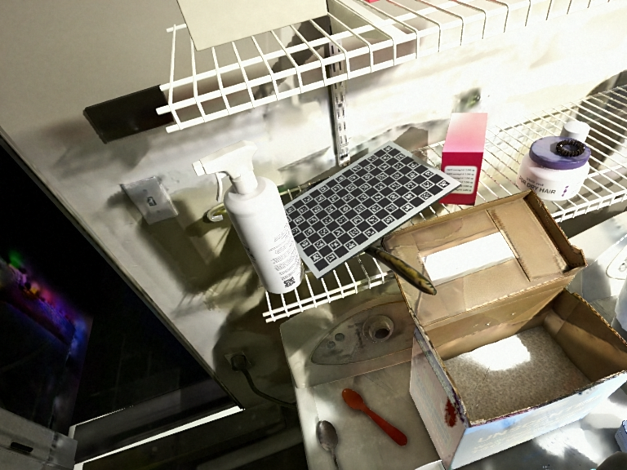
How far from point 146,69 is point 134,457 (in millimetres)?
1589

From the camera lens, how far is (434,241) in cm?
61.8

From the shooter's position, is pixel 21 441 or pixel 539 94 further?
pixel 21 441

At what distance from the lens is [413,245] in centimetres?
61.4

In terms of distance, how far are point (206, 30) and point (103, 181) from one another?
0.434 metres

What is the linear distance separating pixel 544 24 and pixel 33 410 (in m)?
2.137

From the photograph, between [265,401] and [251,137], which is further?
[265,401]

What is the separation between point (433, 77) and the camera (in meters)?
0.746

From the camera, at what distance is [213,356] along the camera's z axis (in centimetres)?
123.4

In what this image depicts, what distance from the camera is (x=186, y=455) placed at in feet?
4.936

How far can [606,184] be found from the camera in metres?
1.162

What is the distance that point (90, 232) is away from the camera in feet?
2.514

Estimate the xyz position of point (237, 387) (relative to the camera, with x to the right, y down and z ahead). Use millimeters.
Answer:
(-305, 619, 1430)

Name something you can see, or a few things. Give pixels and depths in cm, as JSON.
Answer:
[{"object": "white jar", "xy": [565, 189], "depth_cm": 63.4}, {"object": "white spray bottle", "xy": [275, 245], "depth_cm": 53.8}, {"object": "hair tie", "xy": [575, 152], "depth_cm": 60.4}]

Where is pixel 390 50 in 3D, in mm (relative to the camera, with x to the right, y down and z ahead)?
(150, -357, 686)

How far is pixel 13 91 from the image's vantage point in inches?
22.46

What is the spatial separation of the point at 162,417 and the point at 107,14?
1598mm

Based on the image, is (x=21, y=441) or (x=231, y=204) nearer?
(x=231, y=204)
